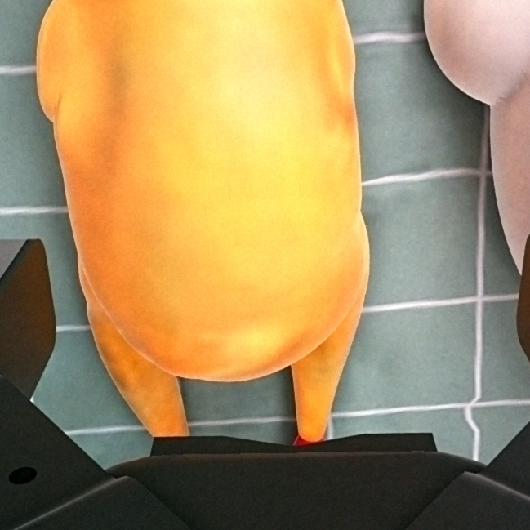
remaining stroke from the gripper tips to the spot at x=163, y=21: 2.8 cm
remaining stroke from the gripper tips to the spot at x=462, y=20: 5.9 cm
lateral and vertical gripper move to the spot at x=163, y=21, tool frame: 2.4 cm to the left / 4.1 cm up
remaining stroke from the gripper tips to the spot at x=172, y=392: 7.5 cm
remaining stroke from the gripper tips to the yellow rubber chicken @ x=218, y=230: 1.5 cm
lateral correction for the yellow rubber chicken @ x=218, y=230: left
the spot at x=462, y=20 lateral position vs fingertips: 4.2 cm to the right
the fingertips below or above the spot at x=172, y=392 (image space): above
